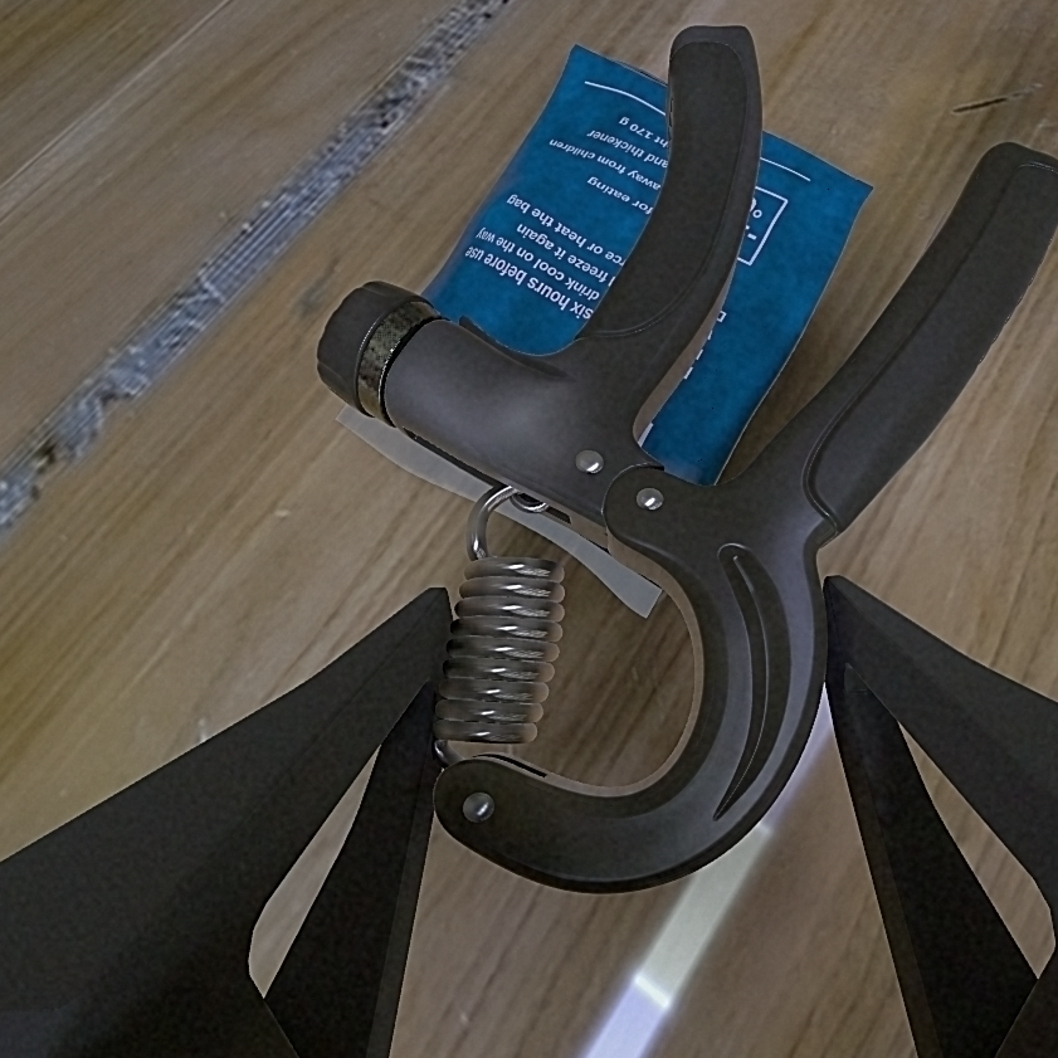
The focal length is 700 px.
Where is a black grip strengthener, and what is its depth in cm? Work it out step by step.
Position in the image: (598, 396)
Endpoints: (434, 806), (762, 133)
Span in the image = sqrt((762 - 434)^2 + (806 - 133)^2) = 749 px
Actual span: about 12.3 cm
Distance = focal length * actual span / span in the image = 700 * 12.3 / 749 = 11.5 cm
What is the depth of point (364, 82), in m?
0.28
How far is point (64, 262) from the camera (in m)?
0.26
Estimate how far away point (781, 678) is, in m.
0.10
